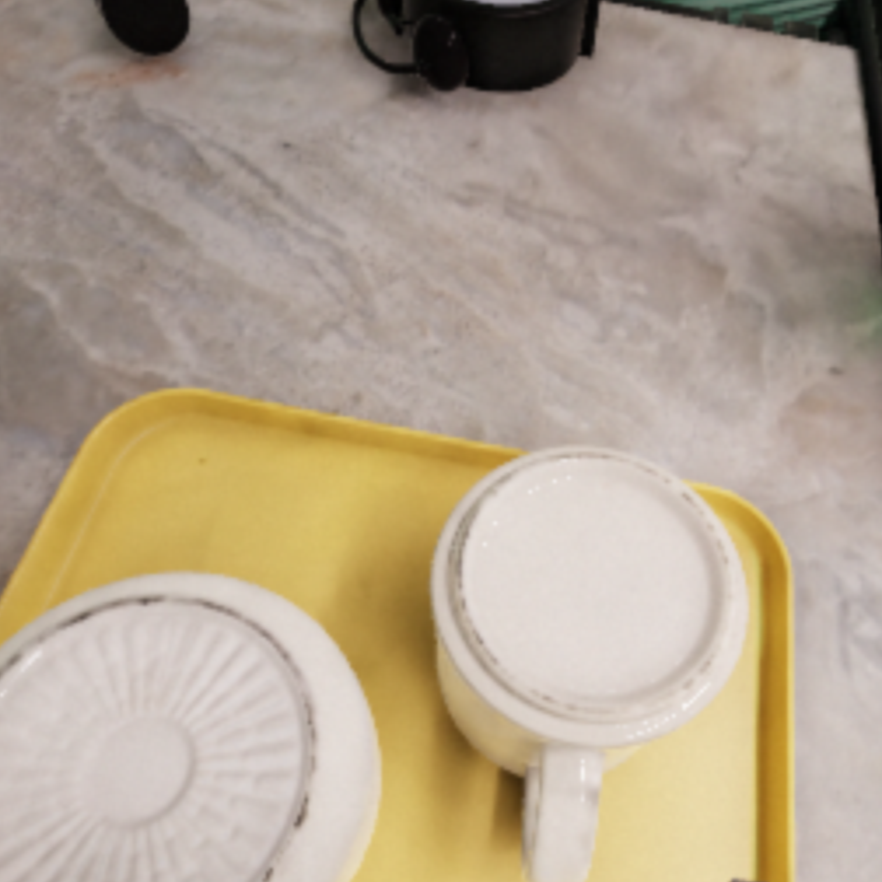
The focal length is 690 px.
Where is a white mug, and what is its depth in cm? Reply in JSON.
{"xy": [631, 568], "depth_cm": 18.3}
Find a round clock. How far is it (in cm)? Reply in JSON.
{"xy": [526, 29], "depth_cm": 35.7}
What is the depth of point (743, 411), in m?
0.308
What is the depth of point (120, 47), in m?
0.373
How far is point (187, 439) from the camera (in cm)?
27.2
